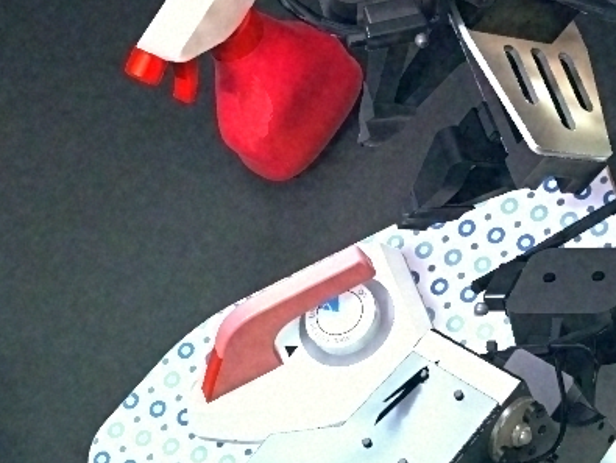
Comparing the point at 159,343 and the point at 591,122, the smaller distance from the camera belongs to the point at 591,122.
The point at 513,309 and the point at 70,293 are 0.44 m apart.
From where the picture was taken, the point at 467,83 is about 1.66 m away.
